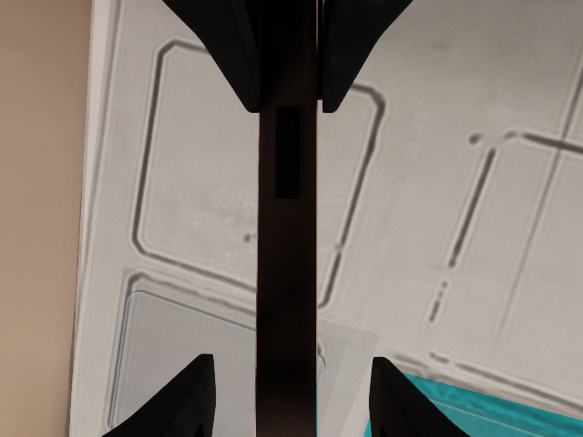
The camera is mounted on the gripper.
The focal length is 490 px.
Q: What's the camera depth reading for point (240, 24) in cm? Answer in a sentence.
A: Its depth is about 8.6 cm.
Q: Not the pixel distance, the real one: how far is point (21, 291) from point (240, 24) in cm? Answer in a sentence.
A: I'd say 28.7 cm.
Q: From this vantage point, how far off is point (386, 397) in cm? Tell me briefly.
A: Maybe 9.3 cm.
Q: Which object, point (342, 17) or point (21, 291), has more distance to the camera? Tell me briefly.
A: Point (21, 291).
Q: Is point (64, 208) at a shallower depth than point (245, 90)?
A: no
